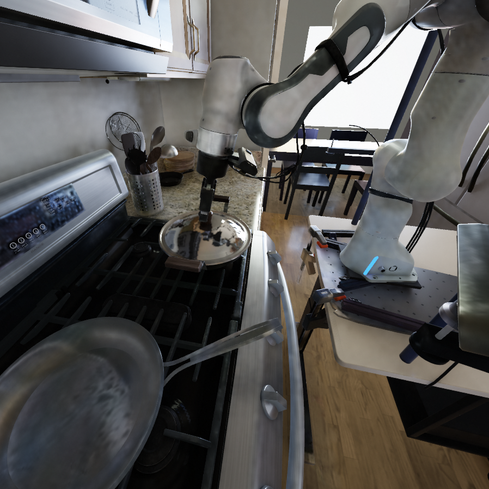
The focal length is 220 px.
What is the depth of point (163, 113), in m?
1.370
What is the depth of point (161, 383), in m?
0.347
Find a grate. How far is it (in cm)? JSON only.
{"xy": [93, 270], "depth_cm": 61.8}
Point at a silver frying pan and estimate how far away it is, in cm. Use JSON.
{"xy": [23, 458], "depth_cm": 30.6}
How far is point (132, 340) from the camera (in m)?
0.437
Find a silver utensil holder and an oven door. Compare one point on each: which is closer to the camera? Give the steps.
Silver utensil holder: at (149, 207), depth ≈ 89.7 cm
Oven door: at (291, 485), depth ≈ 36.1 cm
Compare the depths: 36.1 < 89.7
Closer to the camera: oven door
